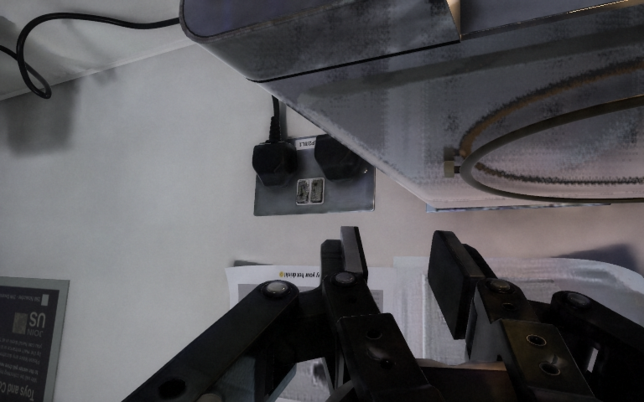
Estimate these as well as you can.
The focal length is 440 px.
Input: I'd like to know the distance between the ring at (450, 172) and the point at (2, 379). Use millimeters.
Output: About 764 mm.
Input: hey which is further back, the ring at (450, 172) or the socket at (349, 193)
Output: The socket.
Input: Check whether the distance from the camera to the point at (417, 255) is below 300 mm. Write 1 for yes and 0 for no.
Output: 0
Input: what depth is the point at (180, 69) at
Use millimeters.
Output: About 610 mm.
Input: What is the distance between the camera and the point at (554, 31)? Use millimeters.
Output: About 113 mm.
